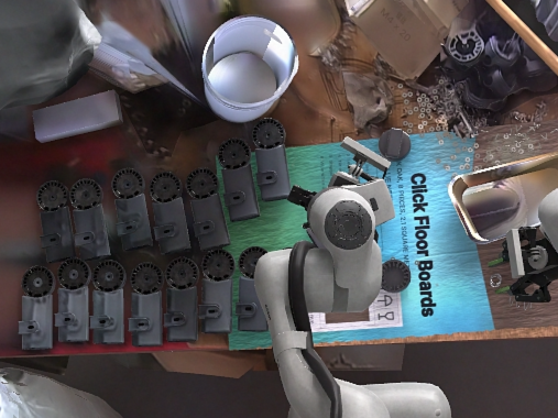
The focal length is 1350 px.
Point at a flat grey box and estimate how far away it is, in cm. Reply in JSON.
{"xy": [108, 108], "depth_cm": 266.2}
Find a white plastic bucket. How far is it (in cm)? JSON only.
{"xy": [244, 83], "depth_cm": 265.2}
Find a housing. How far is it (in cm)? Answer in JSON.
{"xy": [214, 227], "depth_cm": 256.9}
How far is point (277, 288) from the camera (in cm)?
193.4
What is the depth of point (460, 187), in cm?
250.5
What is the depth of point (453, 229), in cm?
252.2
